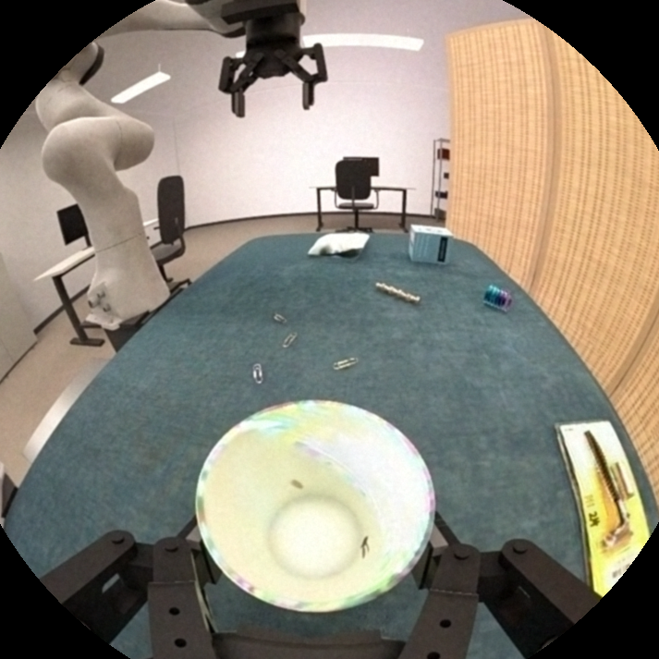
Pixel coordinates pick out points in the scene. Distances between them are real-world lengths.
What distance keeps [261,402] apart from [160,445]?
11.0cm

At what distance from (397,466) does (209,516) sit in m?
0.071

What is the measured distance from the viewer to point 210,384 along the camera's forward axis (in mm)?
258

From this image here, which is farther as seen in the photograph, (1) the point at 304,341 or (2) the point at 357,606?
(1) the point at 304,341

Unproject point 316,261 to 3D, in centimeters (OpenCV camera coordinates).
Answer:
(-2.8, -15.0, 55.8)

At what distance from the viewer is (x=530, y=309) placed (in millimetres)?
371

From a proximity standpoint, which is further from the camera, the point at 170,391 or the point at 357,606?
the point at 170,391

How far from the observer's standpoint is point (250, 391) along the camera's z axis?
0.250m

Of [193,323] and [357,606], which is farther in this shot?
[193,323]

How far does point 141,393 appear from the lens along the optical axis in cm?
24.3

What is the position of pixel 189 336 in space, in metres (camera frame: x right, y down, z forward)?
(-0.198, 0.010, 0.335)

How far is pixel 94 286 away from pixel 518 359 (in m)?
0.705

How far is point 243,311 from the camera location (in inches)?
15.23

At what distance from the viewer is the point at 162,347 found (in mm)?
317

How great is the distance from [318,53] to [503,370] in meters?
0.460

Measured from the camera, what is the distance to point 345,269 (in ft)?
1.672

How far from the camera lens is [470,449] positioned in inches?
7.13
